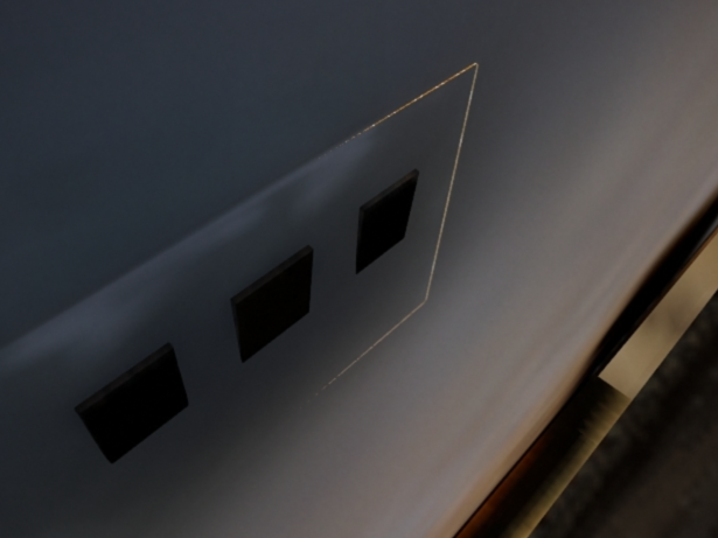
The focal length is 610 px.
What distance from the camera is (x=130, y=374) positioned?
138 mm

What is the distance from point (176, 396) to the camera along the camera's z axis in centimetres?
15.9

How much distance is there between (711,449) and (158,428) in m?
0.134

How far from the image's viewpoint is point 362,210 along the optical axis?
0.176 metres

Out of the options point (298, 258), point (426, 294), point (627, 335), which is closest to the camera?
point (298, 258)

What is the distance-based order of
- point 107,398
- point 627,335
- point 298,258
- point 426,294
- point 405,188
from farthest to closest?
point 627,335 → point 426,294 → point 405,188 → point 298,258 → point 107,398

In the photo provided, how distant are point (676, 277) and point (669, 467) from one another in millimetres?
1825

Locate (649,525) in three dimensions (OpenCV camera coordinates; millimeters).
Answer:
(65, 57, 138)

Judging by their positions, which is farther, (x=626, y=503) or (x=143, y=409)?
(x=626, y=503)

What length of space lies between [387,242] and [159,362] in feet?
0.289

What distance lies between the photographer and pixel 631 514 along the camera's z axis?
0.177 meters

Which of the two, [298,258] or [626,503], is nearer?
[298,258]

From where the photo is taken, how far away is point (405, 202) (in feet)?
0.638

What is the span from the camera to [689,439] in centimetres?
17.7

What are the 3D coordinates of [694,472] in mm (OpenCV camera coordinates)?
(73, 44, 136)

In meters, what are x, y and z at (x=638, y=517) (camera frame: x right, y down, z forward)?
(0.072, 0.065, 0.161)

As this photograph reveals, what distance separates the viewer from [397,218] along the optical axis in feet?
0.648

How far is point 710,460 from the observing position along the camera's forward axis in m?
0.129

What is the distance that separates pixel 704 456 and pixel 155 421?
13.2 centimetres

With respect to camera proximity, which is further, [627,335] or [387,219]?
[627,335]

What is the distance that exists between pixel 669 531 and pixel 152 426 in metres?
0.121

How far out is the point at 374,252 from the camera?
0.657 ft
